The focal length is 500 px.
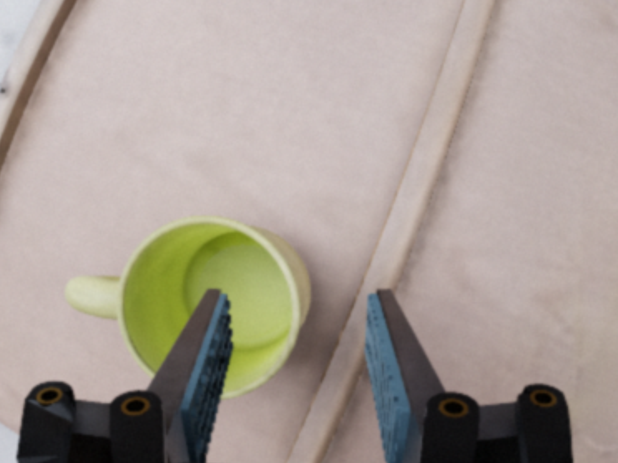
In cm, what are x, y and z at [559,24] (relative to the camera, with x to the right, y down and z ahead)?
(17.1, -13.9, 28.7)

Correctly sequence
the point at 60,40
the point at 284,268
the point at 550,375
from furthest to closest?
1. the point at 60,40
2. the point at 550,375
3. the point at 284,268

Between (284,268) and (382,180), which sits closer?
(284,268)

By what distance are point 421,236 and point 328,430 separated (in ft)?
0.417

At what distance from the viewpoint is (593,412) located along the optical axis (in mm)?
279

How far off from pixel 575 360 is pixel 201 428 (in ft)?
0.862

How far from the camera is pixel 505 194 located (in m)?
0.286

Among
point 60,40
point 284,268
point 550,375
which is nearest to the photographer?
point 284,268

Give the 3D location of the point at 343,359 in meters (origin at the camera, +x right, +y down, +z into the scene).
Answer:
(0.019, 0.073, 0.275)

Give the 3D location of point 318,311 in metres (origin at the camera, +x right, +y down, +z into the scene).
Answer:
(0.005, 0.047, 0.290)

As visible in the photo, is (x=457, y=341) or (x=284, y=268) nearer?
(x=284, y=268)

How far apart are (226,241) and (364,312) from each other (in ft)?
0.295

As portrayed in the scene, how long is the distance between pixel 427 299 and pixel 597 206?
12.8 centimetres

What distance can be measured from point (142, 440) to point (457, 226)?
0.241 m

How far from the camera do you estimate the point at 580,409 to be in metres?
0.280

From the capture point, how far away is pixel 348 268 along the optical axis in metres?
0.290

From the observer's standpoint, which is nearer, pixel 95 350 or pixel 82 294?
pixel 82 294

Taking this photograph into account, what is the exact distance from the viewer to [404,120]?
0.290 metres

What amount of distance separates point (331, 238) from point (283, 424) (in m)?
0.119

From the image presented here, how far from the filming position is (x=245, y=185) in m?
0.294

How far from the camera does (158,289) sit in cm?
24.1

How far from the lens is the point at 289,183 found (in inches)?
11.53

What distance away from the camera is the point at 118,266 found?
29.7 cm
